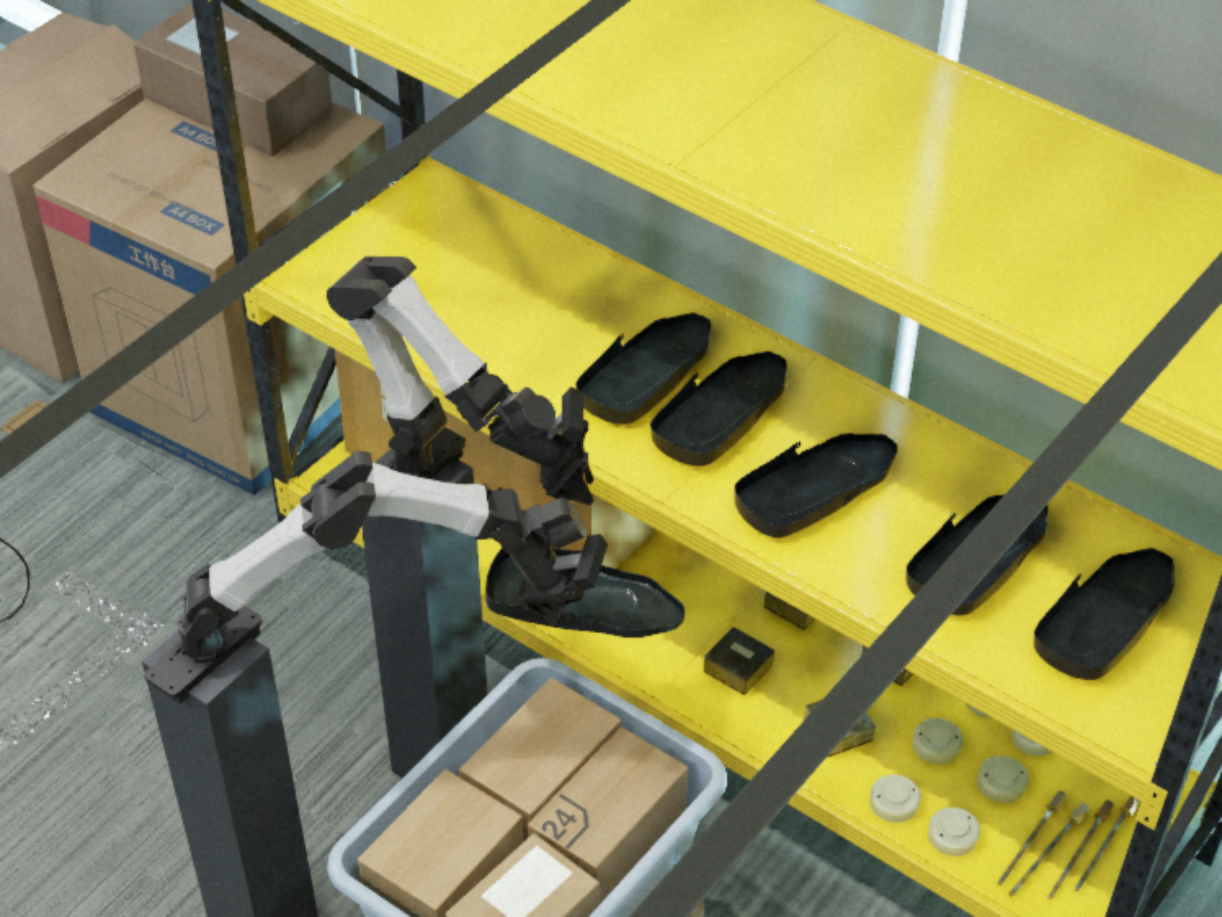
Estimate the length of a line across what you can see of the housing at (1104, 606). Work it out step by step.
Actual span ≈ 15.0 cm
Opposite edges: (1073, 580), (1141, 638)
Apparent span = √((1141 - 1073)² + (638 - 580)²) = 89 px
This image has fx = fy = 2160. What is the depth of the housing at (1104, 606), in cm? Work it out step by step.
Distance from the camera = focal length · actual span / apparent span = 2160 · 15.0 / 89 = 364.0 cm
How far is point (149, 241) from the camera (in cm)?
431.8
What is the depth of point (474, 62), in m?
3.299
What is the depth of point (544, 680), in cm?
379.8
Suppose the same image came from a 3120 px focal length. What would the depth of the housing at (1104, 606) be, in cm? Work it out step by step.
Distance from the camera = focal length · actual span / apparent span = 3120 · 15.0 / 89 = 525.8 cm
